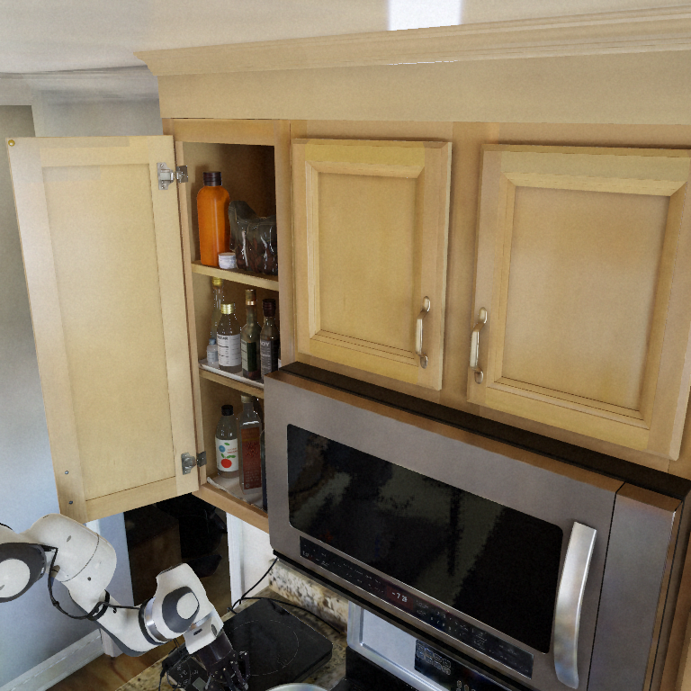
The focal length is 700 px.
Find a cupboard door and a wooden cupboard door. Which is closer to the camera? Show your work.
Cupboard door: at (596, 300), depth ≈ 97.3 cm
Wooden cupboard door: at (138, 337), depth ≈ 156.1 cm
Depths: 97.3 < 156.1
Closer to the camera: cupboard door
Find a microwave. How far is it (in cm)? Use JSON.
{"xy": [348, 467], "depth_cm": 124.8}
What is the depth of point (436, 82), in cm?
105.9
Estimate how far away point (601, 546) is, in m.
0.964
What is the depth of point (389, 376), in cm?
124.3
